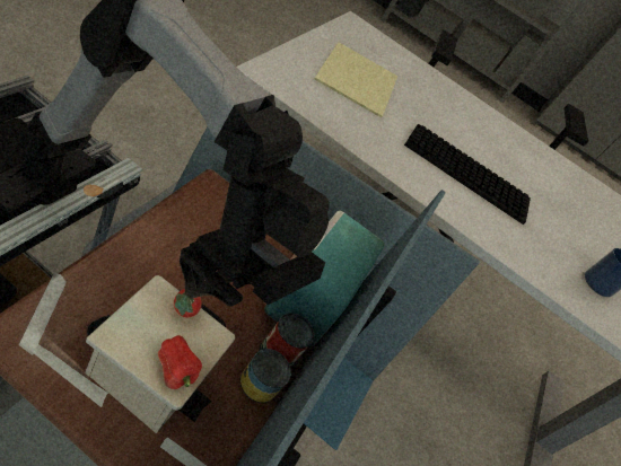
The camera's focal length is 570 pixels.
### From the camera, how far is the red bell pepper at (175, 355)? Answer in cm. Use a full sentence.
Measured from the camera, the red bell pepper at (175, 355) is 72.1 cm away.

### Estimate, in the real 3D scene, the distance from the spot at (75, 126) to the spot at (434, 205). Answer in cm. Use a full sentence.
The spot at (75, 126) and the spot at (434, 205) sit about 57.5 cm from each other.

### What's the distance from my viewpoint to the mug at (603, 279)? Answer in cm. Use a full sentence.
Judging by eye, the mug at (603, 279) is 141.1 cm from the camera.

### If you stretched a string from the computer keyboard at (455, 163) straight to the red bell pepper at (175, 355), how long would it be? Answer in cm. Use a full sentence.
Taking depth into account, the computer keyboard at (455, 163) and the red bell pepper at (175, 355) are 102.6 cm apart.

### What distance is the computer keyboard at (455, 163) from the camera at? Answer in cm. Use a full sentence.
Looking through the camera, the computer keyboard at (455, 163) is about 152.1 cm away.

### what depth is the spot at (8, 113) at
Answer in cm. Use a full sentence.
From the viewpoint of this photo, the spot at (8, 113) is 108.9 cm away.

